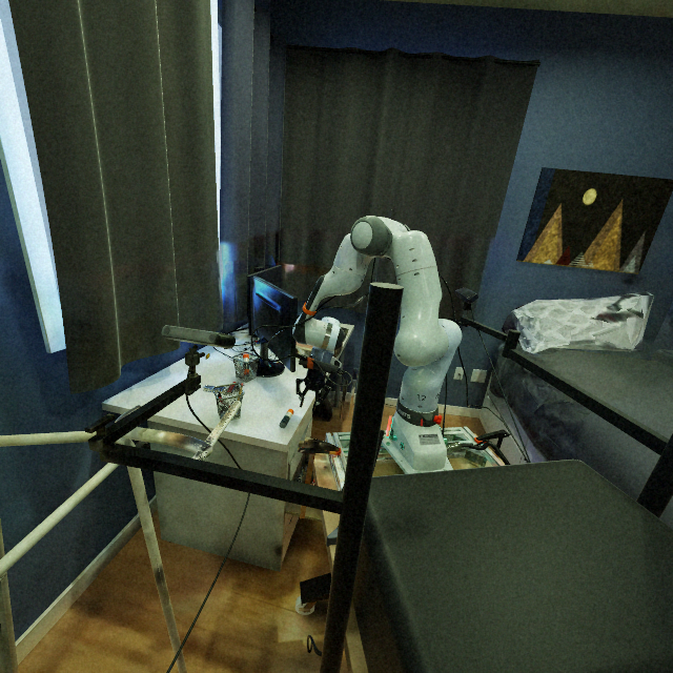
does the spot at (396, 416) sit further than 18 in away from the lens Yep.
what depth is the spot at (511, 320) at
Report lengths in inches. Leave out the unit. 86.1
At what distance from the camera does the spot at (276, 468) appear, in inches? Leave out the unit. 45.2
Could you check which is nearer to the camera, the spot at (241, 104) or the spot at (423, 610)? spot at (423, 610)
